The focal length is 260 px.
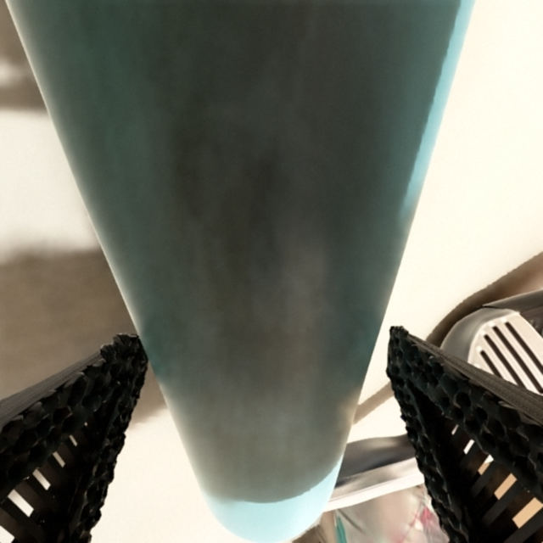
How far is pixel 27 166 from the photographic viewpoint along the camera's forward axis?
7.3cm

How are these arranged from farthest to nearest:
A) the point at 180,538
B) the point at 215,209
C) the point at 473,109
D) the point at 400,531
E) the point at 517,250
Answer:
the point at 400,531
the point at 517,250
the point at 180,538
the point at 473,109
the point at 215,209

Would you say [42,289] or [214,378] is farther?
[42,289]

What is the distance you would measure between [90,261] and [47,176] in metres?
0.029

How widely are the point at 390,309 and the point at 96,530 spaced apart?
9.98 inches

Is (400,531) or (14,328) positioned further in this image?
(400,531)

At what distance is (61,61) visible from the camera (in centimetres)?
2.5

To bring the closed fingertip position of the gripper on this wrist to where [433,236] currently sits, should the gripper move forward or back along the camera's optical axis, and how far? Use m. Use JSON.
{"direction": "forward", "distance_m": 0.081}

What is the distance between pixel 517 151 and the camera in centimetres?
17.5

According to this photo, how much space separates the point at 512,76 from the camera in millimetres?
140

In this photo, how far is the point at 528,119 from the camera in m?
0.163

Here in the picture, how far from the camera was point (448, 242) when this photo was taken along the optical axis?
19.1cm

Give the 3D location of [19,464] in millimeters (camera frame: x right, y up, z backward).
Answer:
(-49, -37, -50)

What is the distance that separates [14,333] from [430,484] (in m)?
0.144

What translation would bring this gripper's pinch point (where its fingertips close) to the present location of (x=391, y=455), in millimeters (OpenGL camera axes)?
(104, -128, -122)

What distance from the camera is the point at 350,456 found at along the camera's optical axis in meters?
0.229

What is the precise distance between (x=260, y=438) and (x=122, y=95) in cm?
6.7

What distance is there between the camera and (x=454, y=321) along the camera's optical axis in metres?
0.271

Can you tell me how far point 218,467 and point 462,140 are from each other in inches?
7.60

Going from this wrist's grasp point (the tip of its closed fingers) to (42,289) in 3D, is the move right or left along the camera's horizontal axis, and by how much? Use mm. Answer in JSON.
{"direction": "left", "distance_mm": 77}

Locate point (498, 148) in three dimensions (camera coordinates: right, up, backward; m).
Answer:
(0.144, 0.078, -0.164)

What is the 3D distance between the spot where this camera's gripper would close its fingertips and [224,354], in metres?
0.057

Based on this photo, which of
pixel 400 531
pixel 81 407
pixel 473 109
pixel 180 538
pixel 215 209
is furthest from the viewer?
pixel 400 531

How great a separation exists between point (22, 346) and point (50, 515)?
0.198 ft

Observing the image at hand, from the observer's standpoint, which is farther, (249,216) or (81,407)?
(81,407)

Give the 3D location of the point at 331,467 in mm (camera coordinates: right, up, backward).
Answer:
(20, -67, -89)

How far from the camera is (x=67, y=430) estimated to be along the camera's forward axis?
0.200ft
